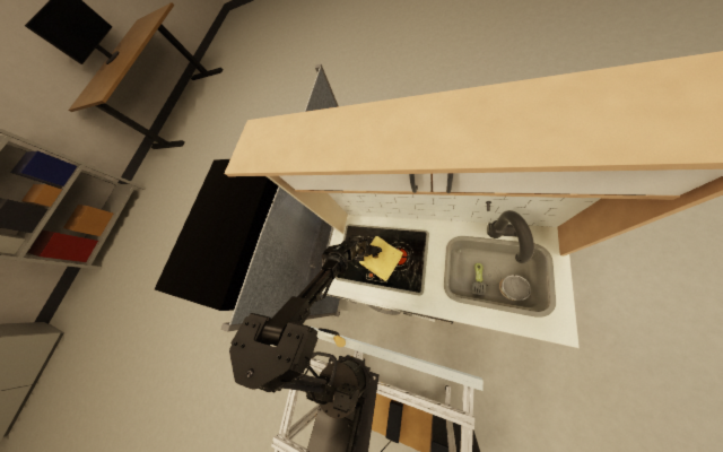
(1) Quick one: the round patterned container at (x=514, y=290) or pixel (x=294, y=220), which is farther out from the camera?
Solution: pixel (x=294, y=220)
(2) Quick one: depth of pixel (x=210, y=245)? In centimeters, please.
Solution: 73.2 centimeters
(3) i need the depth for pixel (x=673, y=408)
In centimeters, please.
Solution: 80.0 centimeters
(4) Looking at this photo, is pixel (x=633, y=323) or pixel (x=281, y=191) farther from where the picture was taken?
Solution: pixel (x=633, y=323)
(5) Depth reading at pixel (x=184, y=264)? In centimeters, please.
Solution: 74.1 centimeters
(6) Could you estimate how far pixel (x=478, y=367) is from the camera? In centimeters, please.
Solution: 102.3 centimeters
